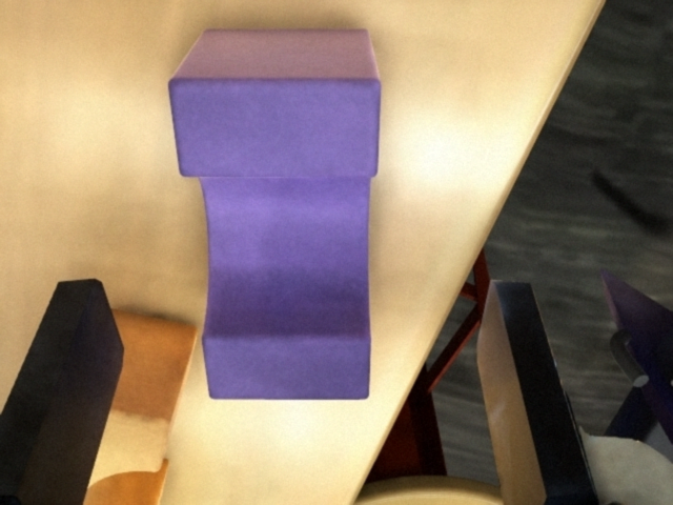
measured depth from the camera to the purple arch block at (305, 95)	0.118m
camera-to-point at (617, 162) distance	1.291m
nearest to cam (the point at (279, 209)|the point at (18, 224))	the point at (279, 209)
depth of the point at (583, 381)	1.570m
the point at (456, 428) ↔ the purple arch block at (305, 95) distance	1.618m
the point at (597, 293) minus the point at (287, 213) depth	1.292m
